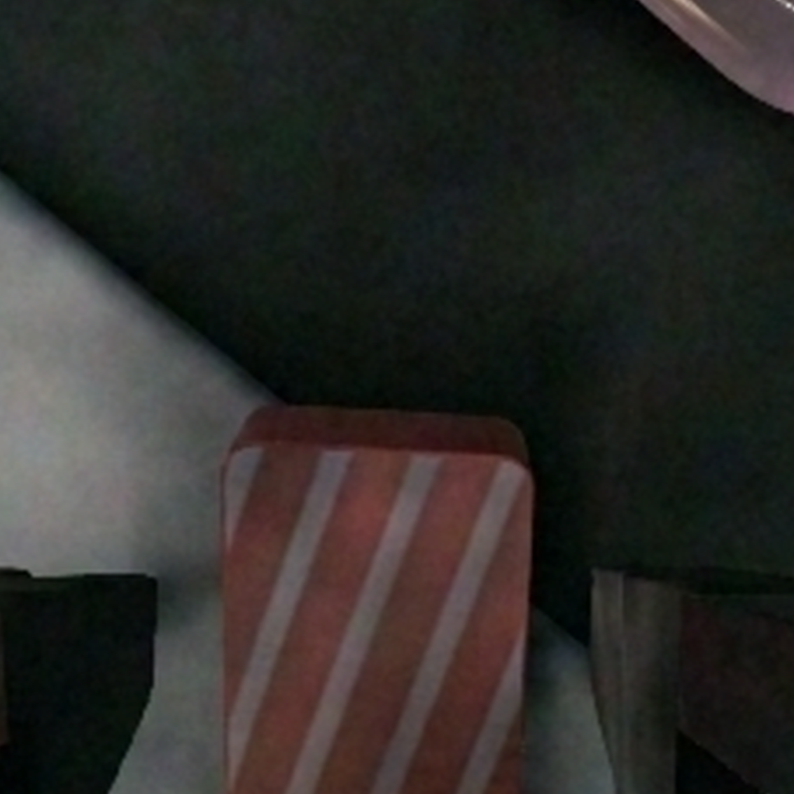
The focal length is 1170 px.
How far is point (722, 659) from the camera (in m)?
0.066
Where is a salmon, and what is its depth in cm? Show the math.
Location: (369, 767)
Edge pixels: (223, 696), (523, 696)
Apparent span = 523 - 223 = 300 px
True span ≈ 2.4 cm
Distance from the camera = focal length * true span / apparent span = 1170 * 2.4 / 300 = 9.4 cm
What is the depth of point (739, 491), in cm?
11.3
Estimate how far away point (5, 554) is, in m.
0.105
